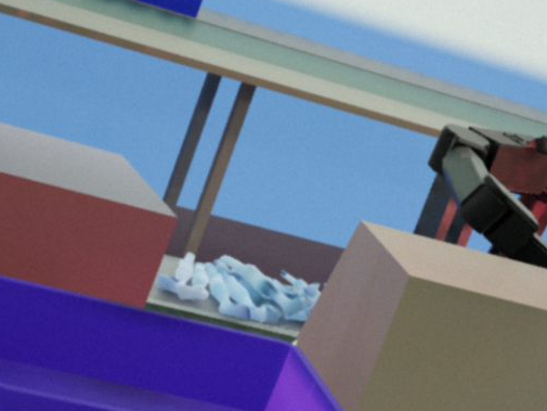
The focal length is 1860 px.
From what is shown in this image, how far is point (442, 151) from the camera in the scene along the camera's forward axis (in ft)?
14.561

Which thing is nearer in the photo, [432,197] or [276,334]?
[276,334]

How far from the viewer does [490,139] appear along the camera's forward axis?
4504mm

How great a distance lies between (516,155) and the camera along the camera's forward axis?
4.540m

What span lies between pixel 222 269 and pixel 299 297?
218mm

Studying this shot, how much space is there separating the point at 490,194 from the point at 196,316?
2.356ft

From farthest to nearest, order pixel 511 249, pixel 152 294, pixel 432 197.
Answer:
pixel 432 197, pixel 511 249, pixel 152 294

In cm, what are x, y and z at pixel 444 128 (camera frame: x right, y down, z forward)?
(40.9, -18.4, 445.1)

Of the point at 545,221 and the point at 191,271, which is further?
the point at 545,221

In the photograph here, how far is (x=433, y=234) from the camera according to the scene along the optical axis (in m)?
4.688

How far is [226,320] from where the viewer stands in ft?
12.744

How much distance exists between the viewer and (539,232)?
4.832 meters

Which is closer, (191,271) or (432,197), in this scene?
(191,271)

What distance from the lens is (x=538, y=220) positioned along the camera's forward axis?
15.721 feet

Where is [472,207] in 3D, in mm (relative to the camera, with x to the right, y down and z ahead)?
(438, 5, 4090)

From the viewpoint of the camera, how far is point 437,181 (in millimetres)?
4693

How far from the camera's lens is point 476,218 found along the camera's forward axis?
4.093 metres

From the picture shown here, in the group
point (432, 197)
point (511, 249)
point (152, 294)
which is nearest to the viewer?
point (152, 294)

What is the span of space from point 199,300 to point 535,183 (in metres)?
1.096

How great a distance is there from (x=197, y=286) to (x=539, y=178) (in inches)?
43.73

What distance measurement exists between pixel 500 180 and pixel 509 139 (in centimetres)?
11.2

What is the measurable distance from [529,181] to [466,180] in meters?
0.491

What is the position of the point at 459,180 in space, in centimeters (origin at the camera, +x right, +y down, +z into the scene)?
(42.1, -5.6, 420.4)
